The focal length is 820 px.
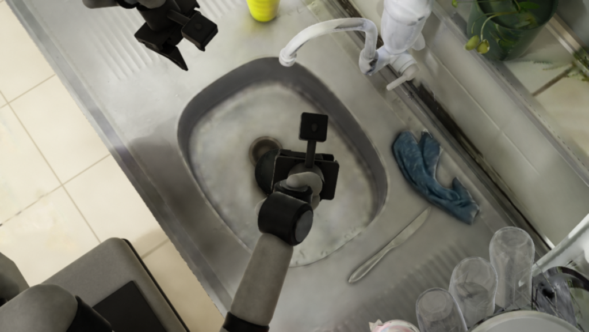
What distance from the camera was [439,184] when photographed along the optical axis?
4.844 ft

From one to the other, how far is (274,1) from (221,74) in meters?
0.171

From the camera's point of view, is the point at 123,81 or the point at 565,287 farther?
the point at 123,81

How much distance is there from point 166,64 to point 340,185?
16.00 inches

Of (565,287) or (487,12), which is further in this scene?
(565,287)

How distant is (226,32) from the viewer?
1.593m

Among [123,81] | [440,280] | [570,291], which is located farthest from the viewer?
[123,81]

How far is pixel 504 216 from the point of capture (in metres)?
1.452

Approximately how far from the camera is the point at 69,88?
1.531 meters

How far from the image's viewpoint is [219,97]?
1.622m

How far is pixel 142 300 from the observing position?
2.030 m

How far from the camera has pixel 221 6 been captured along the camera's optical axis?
5.291 feet

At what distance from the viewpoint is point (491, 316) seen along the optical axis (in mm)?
1188

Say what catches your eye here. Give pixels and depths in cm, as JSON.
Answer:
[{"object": "white water fixture", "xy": [405, 18], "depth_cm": 121.9}, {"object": "white tap spout", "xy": [370, 28], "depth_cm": 120.2}, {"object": "blue cloth", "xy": [418, 155], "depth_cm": 149.3}]

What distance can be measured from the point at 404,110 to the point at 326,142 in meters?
0.181

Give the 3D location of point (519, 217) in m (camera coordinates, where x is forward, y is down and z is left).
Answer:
(1.450, 0.091, -0.395)

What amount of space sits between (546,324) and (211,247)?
0.596 meters

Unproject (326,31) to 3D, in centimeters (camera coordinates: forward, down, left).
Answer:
(114.2, -18.5, -4.4)
